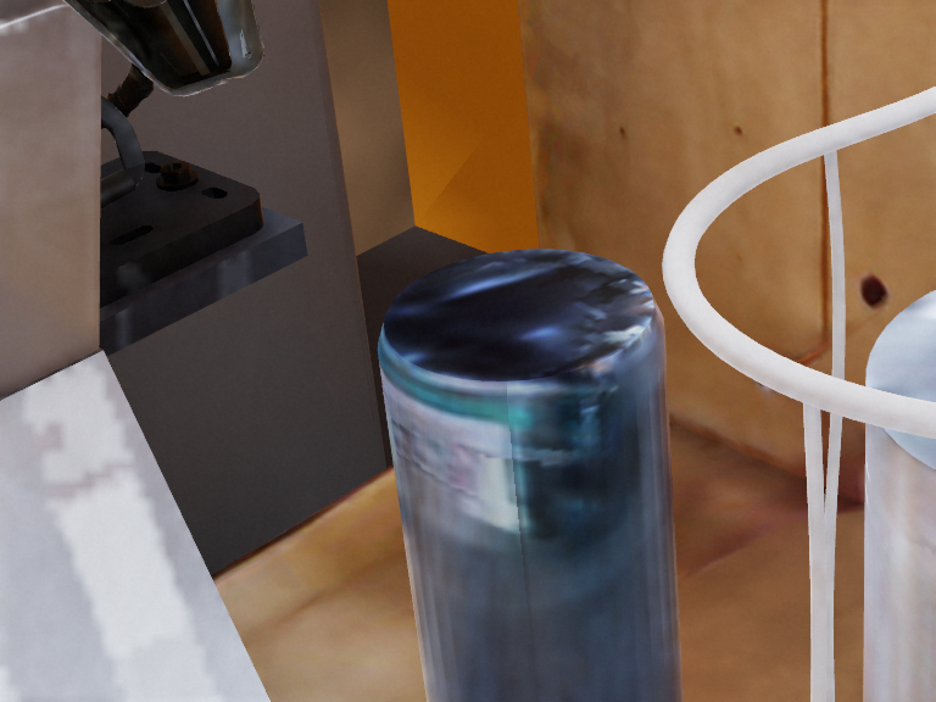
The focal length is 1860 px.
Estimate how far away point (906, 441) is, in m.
0.216
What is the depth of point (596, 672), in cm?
29.8
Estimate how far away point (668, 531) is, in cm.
30.0
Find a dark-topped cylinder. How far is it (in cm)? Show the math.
Pixel: (558, 579)
Endpoints: (407, 561), (674, 536)
Size in the image = sqrt((674 - 407)^2 + (561 - 536)^2) = 268 px
Actual size: about 4.3 cm
Distance from the camera = focal length * actual size / size in the image = 1860 * 4.3 / 268 = 29.8 cm
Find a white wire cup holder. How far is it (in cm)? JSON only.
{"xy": [689, 230], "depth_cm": 23.0}
